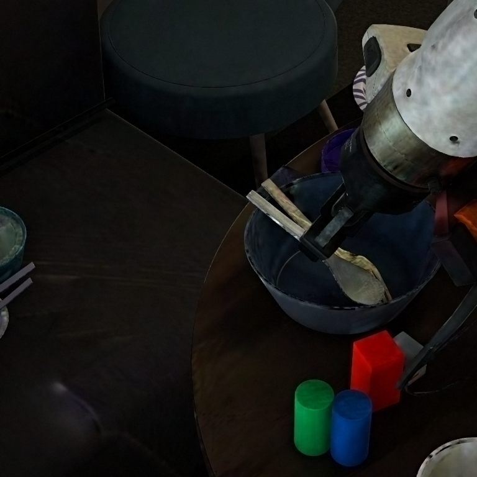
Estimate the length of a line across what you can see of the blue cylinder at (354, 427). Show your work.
Actual size ≈ 2.9 cm
Edges: (331, 426), (370, 428)
Apparent size = sqrt((370 - 331)^2 + (428 - 426)^2) = 39 px
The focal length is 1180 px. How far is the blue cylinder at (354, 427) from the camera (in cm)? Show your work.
Depth = focal length * actual size / apparent size = 1180 * 2.9 / 39 = 87.7 cm
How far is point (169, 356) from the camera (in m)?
1.882
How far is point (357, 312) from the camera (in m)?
0.961
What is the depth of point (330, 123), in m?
2.802
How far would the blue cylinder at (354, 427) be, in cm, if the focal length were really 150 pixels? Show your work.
Depth = focal length * actual size / apparent size = 150 * 2.9 / 39 = 11.2 cm
